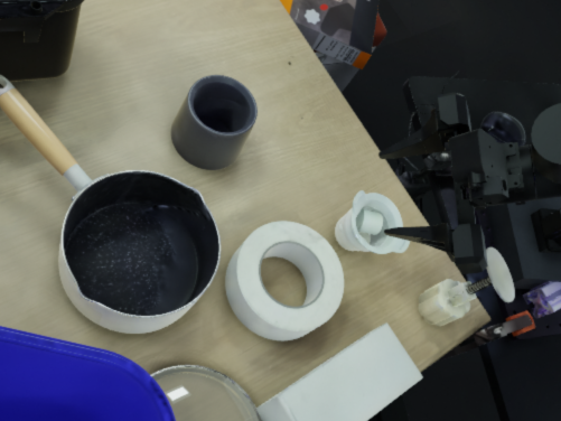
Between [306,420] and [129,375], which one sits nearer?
[129,375]

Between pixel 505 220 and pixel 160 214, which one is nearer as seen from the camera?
pixel 160 214

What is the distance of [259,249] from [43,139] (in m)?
0.263

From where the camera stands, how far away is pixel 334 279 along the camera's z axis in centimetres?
76.3

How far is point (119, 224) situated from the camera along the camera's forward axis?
0.744 metres

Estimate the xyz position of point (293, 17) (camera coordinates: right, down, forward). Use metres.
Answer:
(0.024, -0.352, 1.171)

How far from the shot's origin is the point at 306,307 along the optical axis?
735 millimetres

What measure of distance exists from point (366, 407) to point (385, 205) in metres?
0.247

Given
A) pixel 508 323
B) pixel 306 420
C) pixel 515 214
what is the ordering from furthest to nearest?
pixel 515 214
pixel 508 323
pixel 306 420

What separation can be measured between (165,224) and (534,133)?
1.379ft

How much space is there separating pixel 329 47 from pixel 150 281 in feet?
2.161

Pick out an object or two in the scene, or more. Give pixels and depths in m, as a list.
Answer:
- white saucepan [161,265]: 0.742 m
- white box [348,387]: 0.704 m
- dark grey cup [226,120]: 0.844 m
- cream faceted cylinder [446,293]: 0.814 m

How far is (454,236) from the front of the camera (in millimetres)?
637

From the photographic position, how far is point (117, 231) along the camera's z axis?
2.426ft

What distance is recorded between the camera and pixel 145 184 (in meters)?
0.723

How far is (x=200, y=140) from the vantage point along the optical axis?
76.7cm

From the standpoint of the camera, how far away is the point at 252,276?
2.386 ft

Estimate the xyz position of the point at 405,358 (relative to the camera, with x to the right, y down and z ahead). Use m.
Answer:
(0.145, 0.172, 0.743)
